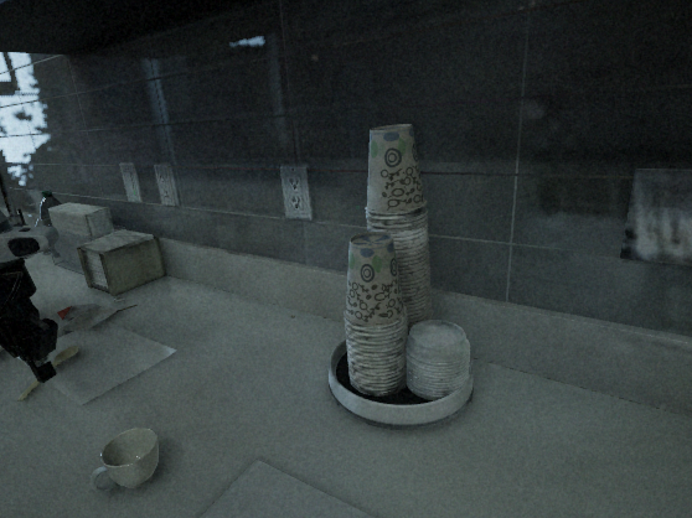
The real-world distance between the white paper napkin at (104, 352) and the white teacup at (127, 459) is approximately 0.338 m.
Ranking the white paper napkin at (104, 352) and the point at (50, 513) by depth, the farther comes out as the white paper napkin at (104, 352).
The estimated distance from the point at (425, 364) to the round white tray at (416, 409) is 0.060 m.
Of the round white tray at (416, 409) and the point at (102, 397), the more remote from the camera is the point at (102, 397).
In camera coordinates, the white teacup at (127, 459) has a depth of 0.518 m.
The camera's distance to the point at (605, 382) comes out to 0.609 m.
